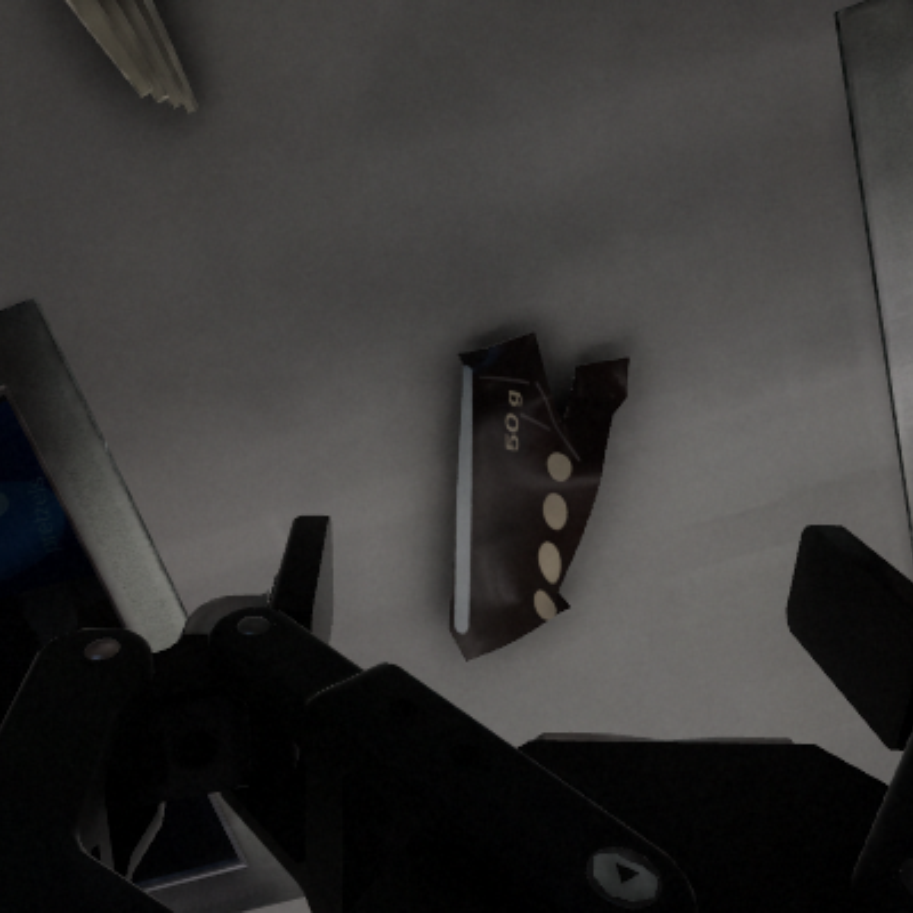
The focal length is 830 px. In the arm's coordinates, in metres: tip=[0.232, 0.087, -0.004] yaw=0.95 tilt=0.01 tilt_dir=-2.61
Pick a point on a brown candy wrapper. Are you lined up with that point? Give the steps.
Brown candy wrapper: at (498, 542)
Spot straight below the gripper: (530, 492)
Offset right in the image ≈ -0.006 m
Offset up in the image ≈ -0.012 m
Image right, in the arm's axes = (cos(yaw), sin(yaw)) = (cos(0.95), sin(0.95)) = (0.582, 0.813)
Image up, in the arm's axes = (-sin(yaw), cos(yaw)) = (-0.813, 0.582)
Move = offset right · image right + offset up · image up = -0.006 · (0.582, 0.813) + (-0.012) · (-0.813, 0.582) = (0.006, -0.012) m
Target = tip + move = (0.232, 0.087) + (0.006, -0.012) = (0.238, 0.075) m
Length of the move = √(0.006² + (-0.012)²) = 0.013 m
Lined up (within 0.02 m)? 0.013 < 0.02, so yes
